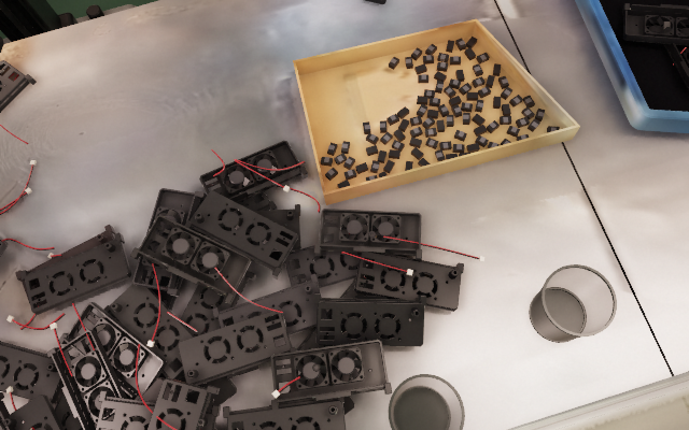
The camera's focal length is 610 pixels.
Prompt: Is the separation between the fan housing @ (393, 281) and the camera under 200 cm? Reply YES or NO.
Response: YES

Prompt: Estimate the distance between the camera and point (172, 404).
Response: 71.1 cm

Prompt: Let me check the distance from the fan housing @ (393, 281) to point (172, 404).
Response: 30.9 cm

Prompt: From where this photo was taken, how far away is point (451, 221)?
Response: 85.4 cm

Prompt: camera to point (340, 273) distance pls
Response: 82.3 cm

Prompt: camera to point (272, 304) distance pls
Response: 79.9 cm

Prompt: Work out how far point (26, 337) is from the camera's viewpoint.
Response: 83.6 cm

